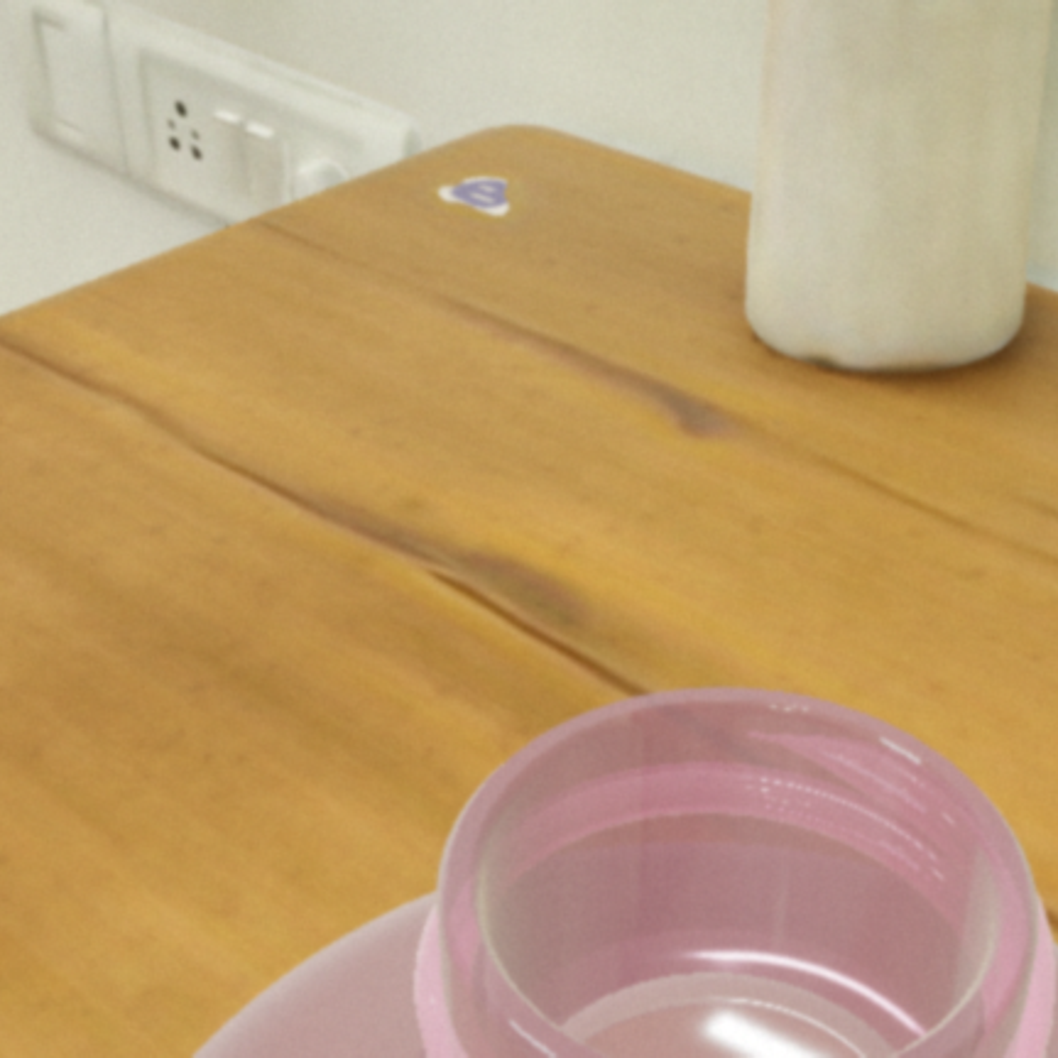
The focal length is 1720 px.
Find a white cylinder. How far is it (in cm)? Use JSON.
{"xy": [909, 123], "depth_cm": 45.8}
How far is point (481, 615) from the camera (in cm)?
40.0
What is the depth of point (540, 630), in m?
0.396
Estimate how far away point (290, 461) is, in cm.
45.5
